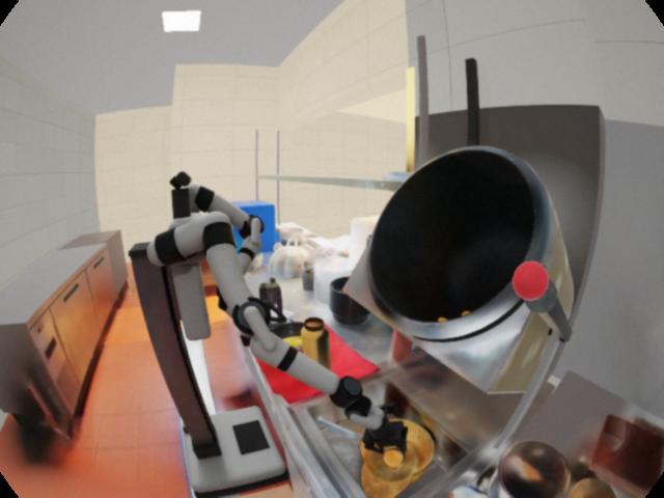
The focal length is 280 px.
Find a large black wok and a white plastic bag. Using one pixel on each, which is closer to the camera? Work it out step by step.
Large black wok: at (469, 215), depth ≈ 70.6 cm
White plastic bag: at (289, 266), depth ≈ 156.2 cm
Compare the depths: 70.6 < 156.2
Answer: large black wok
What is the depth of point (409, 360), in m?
0.896
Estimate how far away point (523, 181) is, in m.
0.450
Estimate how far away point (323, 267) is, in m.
1.417
